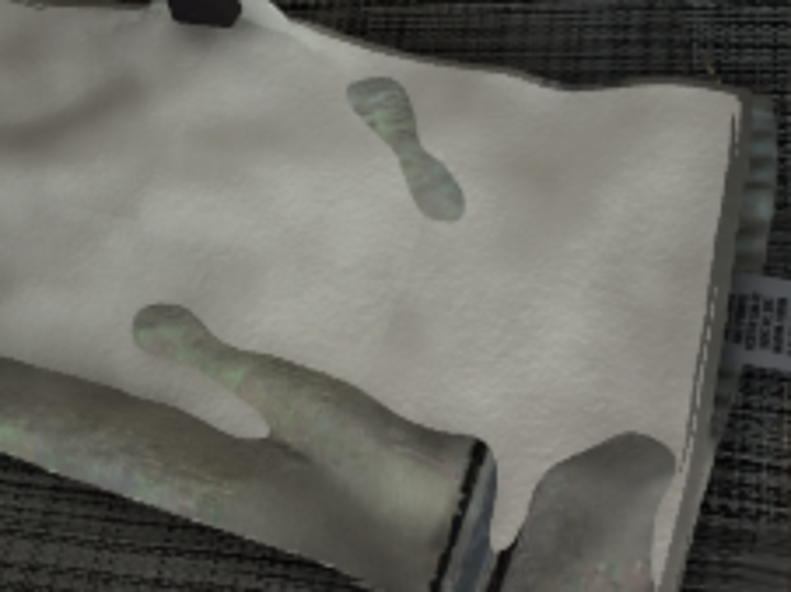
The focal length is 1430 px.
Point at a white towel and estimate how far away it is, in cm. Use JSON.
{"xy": [561, 267], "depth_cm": 36.8}
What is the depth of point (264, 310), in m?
0.389
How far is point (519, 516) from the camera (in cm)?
34.2
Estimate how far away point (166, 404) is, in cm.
39.3
